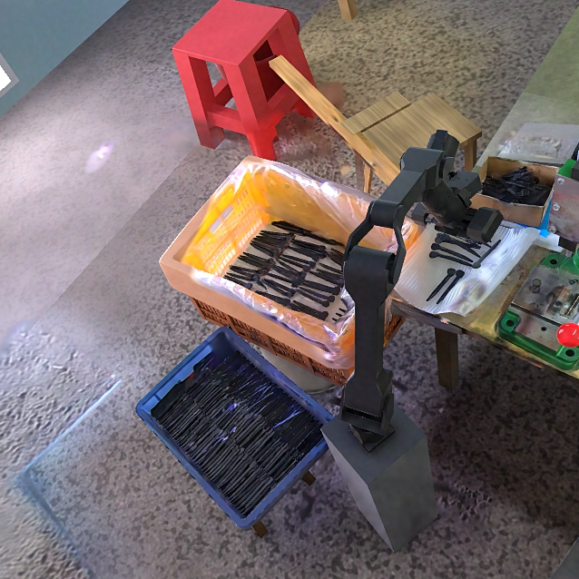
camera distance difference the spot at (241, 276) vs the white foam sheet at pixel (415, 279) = 0.32 m
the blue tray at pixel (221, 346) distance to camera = 1.61 m
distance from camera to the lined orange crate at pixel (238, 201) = 1.62 m
